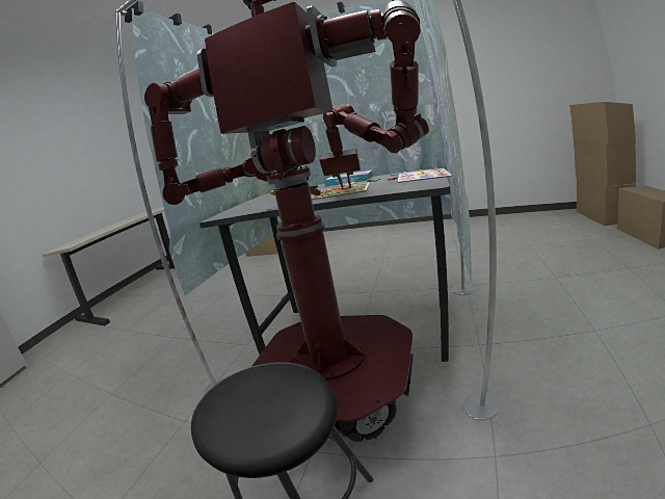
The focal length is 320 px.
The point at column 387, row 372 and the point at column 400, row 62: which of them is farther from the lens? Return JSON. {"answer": "point at column 387, row 372"}
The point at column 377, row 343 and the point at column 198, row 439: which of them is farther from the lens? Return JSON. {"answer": "point at column 377, row 343"}
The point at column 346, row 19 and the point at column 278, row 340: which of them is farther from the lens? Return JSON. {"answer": "point at column 278, row 340"}
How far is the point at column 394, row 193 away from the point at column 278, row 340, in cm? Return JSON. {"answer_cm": 72}
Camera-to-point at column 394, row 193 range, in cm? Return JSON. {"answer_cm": 102}
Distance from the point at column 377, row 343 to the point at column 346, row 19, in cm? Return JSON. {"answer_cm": 102}
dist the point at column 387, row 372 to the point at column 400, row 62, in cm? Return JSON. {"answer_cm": 89}
